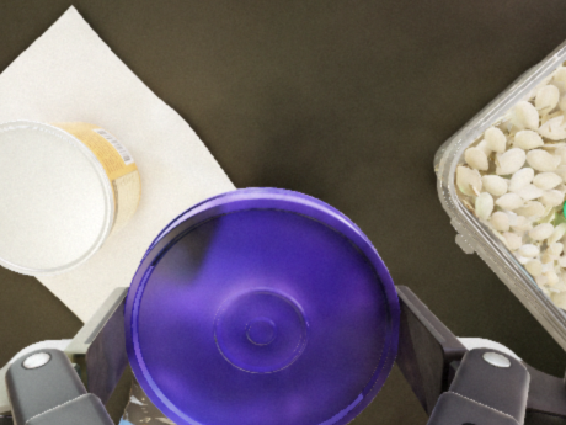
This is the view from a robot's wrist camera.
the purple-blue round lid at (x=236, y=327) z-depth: 0.115 m
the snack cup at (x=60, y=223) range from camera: 0.193 m
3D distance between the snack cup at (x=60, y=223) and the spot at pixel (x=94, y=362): 0.133 m
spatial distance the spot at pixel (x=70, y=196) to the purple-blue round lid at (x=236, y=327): 0.133 m
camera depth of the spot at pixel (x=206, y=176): 0.247 m
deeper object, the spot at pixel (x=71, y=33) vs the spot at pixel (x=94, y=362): the spot at pixel (x=71, y=33)
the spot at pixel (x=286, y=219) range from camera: 0.108 m
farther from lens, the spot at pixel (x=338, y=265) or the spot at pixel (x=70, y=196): the spot at pixel (x=70, y=196)
